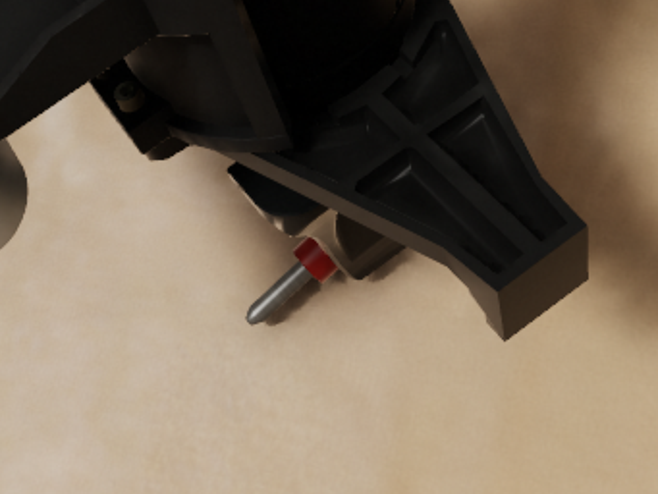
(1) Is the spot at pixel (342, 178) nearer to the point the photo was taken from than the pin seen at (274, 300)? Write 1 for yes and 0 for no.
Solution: 1
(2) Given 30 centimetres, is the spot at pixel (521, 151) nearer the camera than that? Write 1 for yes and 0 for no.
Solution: 1
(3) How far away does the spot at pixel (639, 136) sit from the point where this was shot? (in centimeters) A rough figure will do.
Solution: 29
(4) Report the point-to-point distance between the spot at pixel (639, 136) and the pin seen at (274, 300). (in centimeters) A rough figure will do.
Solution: 11
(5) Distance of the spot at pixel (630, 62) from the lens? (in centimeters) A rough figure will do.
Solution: 30
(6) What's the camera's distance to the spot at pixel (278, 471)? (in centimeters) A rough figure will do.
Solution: 28
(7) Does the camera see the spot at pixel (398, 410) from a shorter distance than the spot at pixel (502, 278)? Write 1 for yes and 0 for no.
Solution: 0
